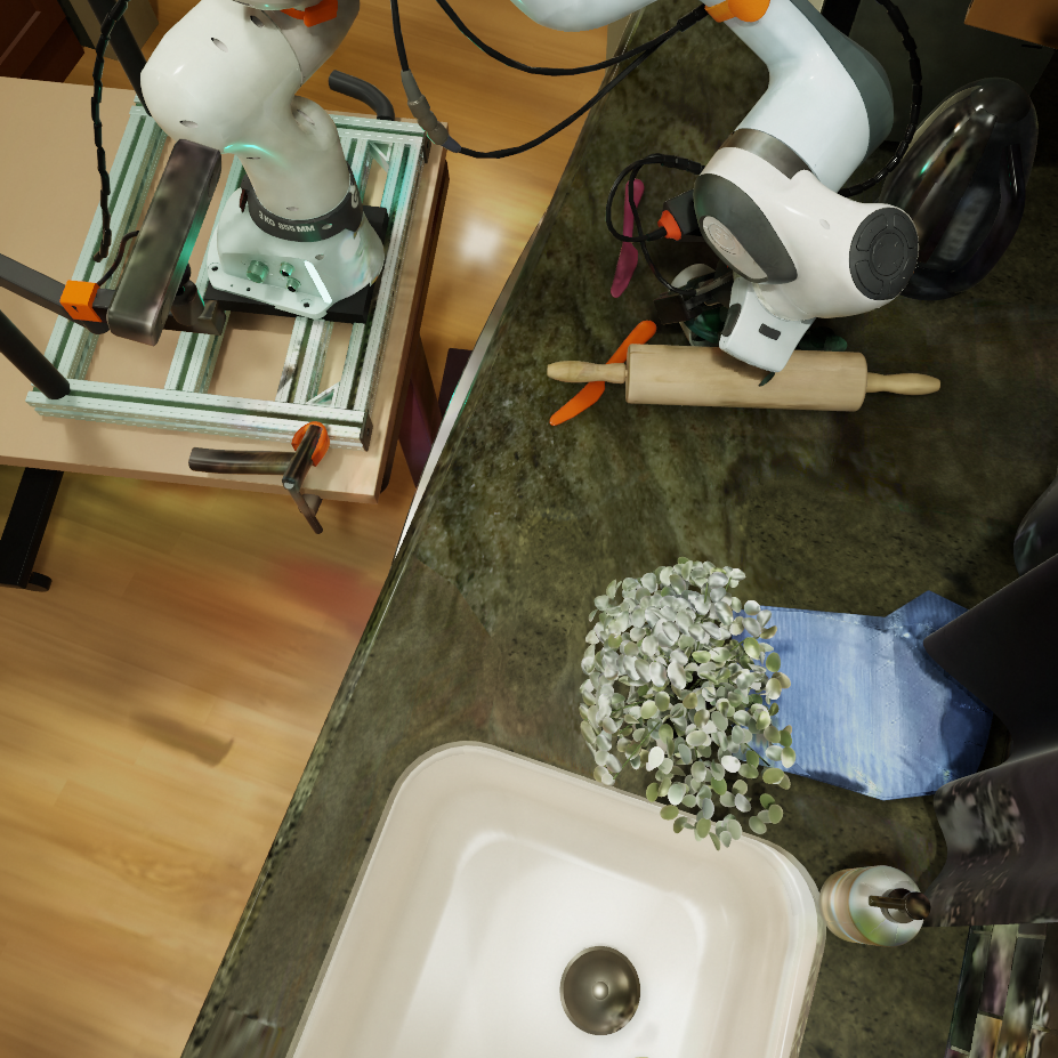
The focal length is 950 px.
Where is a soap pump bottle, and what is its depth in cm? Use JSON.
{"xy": [855, 890], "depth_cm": 78.4}
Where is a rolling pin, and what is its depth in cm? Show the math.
Pixel: (846, 373)
Opposite edges: (546, 370), (940, 385)
Size in pixels = √((940 − 546)² + (385 − 370)²) = 394 px
Real size ≈ 42.5 cm
Distance = focal length × real size ÷ size in pixels = 950 × 42.5 ÷ 394 = 102.5 cm
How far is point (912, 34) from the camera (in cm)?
103.9
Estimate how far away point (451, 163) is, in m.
2.318
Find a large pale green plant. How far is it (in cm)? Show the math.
Pixel: (684, 683)
Opposite edges: (676, 565), (694, 835)
Size in pixels = √((694 − 676)² + (835 − 565)²) = 271 px
Real size ≈ 22.0 cm
Distance = focal length × real size ÷ size in pixels = 950 × 22.0 ÷ 271 = 77.1 cm
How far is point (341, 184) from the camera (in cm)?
109.6
